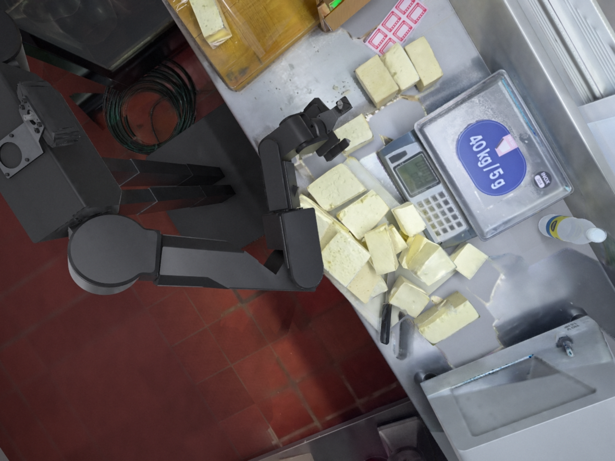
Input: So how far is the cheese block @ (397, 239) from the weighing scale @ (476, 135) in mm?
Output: 321 mm
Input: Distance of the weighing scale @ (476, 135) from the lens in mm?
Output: 903 mm
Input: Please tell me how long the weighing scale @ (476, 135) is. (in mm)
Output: 345 mm
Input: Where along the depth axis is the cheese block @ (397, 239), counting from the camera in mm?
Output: 988 mm
